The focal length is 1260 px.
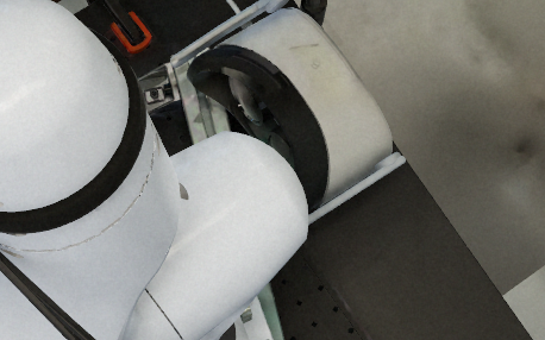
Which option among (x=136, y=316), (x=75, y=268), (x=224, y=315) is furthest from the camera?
(x=224, y=315)

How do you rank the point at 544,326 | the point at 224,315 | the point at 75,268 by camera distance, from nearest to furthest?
the point at 75,268 → the point at 224,315 → the point at 544,326

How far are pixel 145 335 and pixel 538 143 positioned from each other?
4.413 feet

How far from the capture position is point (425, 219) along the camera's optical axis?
1.253 meters

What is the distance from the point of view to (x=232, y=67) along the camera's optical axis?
1.116m

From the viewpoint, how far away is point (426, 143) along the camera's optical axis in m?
2.020

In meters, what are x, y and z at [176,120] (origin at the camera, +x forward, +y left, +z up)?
(1.260, 0.096, 0.049)

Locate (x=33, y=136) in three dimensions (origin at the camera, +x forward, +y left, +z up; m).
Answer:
(0.566, 0.107, 0.015)

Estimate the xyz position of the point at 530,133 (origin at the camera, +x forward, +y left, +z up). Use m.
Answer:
(2.026, -0.414, 0.058)

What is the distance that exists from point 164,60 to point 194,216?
0.503 meters

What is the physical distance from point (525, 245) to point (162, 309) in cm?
128.6

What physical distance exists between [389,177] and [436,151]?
2.525ft

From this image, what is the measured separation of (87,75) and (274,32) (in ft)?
1.865

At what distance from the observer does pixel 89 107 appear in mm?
582

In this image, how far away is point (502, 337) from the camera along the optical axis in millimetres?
1227

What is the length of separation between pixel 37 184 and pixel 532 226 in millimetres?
1502

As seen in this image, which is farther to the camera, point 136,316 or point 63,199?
point 136,316

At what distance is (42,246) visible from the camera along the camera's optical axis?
25.06 inches

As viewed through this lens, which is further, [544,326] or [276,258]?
[544,326]

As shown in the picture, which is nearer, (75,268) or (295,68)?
(75,268)

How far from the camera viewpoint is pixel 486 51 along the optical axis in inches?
80.87

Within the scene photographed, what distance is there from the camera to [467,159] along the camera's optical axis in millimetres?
2015

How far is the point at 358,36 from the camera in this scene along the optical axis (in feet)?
6.742
